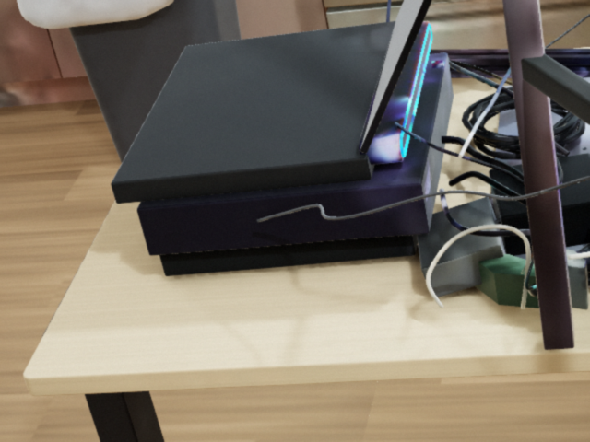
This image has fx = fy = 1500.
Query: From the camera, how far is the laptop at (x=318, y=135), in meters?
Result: 1.68 metres
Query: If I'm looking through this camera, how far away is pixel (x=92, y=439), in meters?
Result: 2.82 metres
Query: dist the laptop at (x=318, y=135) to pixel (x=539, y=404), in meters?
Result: 1.14 metres
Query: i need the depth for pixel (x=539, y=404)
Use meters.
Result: 2.65 metres
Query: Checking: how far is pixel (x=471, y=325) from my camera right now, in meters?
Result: 1.54 metres
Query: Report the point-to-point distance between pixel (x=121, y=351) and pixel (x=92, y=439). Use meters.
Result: 1.23 metres
